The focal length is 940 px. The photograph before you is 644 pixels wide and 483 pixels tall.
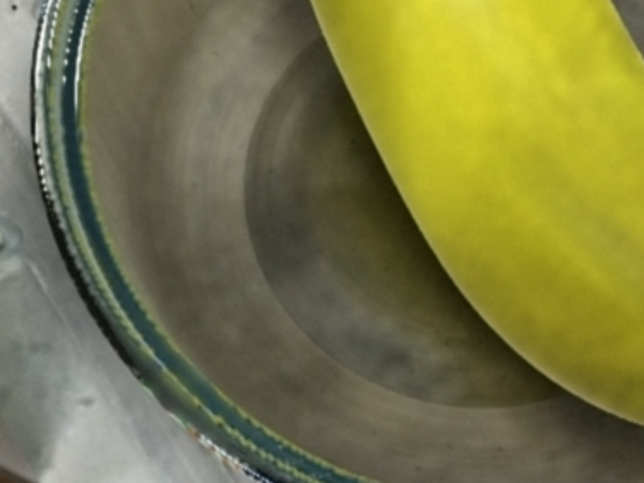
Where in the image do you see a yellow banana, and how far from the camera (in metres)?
(480, 65), 0.099 metres

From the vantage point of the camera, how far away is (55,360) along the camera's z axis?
0.387ft

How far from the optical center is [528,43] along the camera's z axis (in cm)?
9.9

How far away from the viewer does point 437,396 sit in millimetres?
115

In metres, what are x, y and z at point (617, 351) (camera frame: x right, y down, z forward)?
(0.028, 0.011, 0.090)

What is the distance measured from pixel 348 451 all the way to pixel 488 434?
0.017 meters

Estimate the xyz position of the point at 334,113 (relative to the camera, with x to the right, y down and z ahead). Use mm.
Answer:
(2, -17, 129)

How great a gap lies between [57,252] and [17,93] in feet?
0.079

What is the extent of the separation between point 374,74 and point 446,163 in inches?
0.51

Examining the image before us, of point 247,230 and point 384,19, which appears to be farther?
point 247,230

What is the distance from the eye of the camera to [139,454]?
11.4 centimetres

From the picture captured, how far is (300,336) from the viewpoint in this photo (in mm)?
118

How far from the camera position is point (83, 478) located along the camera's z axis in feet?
0.370

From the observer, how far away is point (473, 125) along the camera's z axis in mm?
99

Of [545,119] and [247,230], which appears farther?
[247,230]

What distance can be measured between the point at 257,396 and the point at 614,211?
4.7 centimetres

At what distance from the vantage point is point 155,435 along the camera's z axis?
0.116 metres
